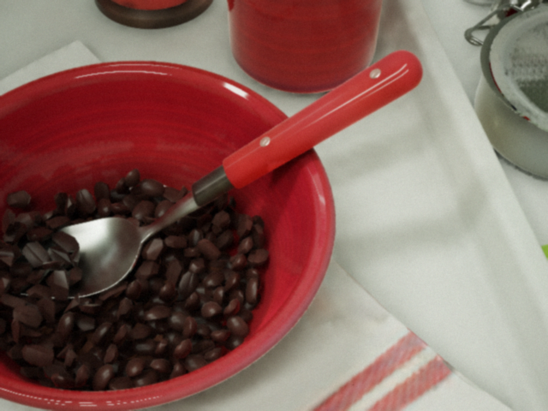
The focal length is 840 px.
Prompt: Would the red handled spoon at (301, 133) be farther from the viewpoint than pixel (501, 47)?
A: No B: Yes
Response: A

Prompt: Would pixel (257, 61) be farther from the viewpoint than pixel (379, 264)?
A: Yes B: No
Response: A

Prompt: Is pixel (475, 306) less than 900 mm from the camera?
A: Yes B: No
Response: A

Prompt: What depth would a depth sensor at the camera report for pixel (77, 367)?
A: 40 mm B: 318 mm C: 79 mm D: 159 mm
Response: B

Prompt: Quick sanity check: pixel (185, 66) more than 200 mm out from the camera?
A: Yes B: No
Response: A

Prompt: How far back from the lens is pixel (338, 336)?
A: 343 mm B: 678 mm
Response: A

